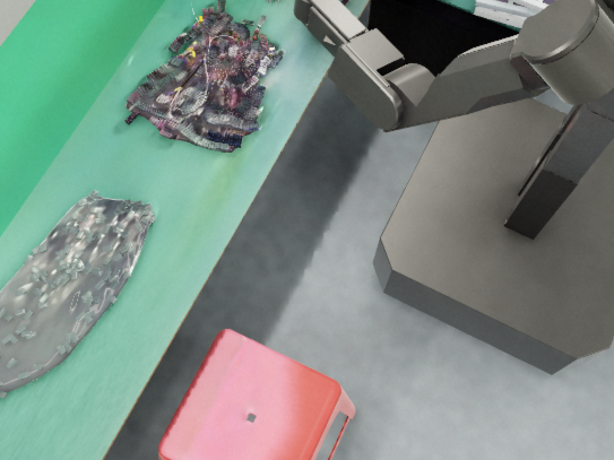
How far does the red stool at pixel x=223, y=457 lie from the point of view of this shot? No need to be exact.
Roughly 1.7 metres
What depth would a depth sensor at the camera report for the parts tray at pixel x=481, y=1? No need to be exact.
Roughly 2.1 metres
What depth does the camera see point x=97, y=86 at? No need to be exact.
Roughly 1.6 metres
Okay, how far behind point x=236, y=193 does point x=276, y=271 sit? No need to be exact.
Roughly 0.7 metres
Depth check: is point x=208, y=197 in front of point x=441, y=349 from the camera's point of view?
Yep
Measure the straight-line distance from the parts tray at pixel x=481, y=1 to the red stool at pixel x=223, y=457. No need to be exact.
Roughly 1.2 metres
Is point x=387, y=193 further away from the camera than point x=349, y=59?
Yep
